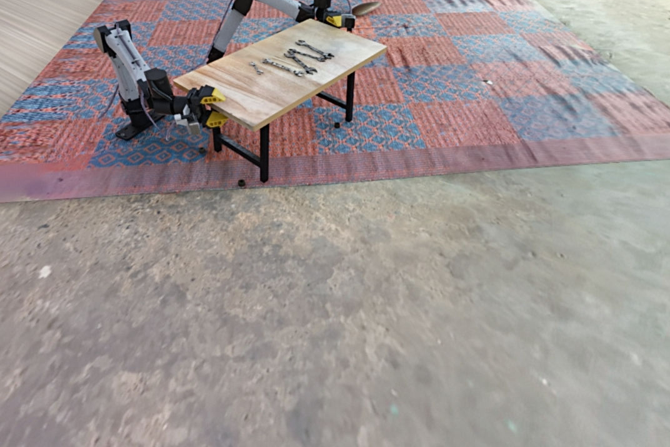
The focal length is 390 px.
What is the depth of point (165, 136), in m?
1.131
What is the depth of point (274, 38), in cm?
144.7
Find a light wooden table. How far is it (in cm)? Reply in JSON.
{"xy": [255, 112], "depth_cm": 111.3}
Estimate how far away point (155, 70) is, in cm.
108.5
